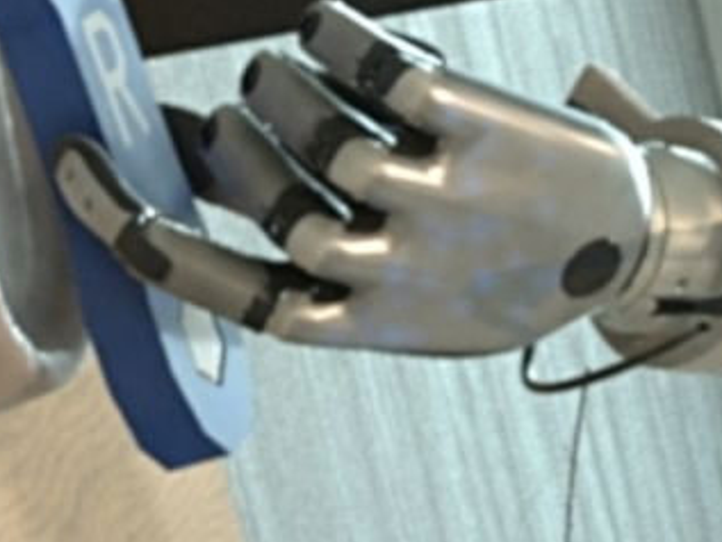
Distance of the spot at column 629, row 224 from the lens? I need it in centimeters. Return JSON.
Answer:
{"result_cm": 107.8}
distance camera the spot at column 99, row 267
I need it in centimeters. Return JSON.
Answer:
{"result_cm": 106.4}
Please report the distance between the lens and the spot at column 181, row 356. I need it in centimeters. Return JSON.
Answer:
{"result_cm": 106.8}
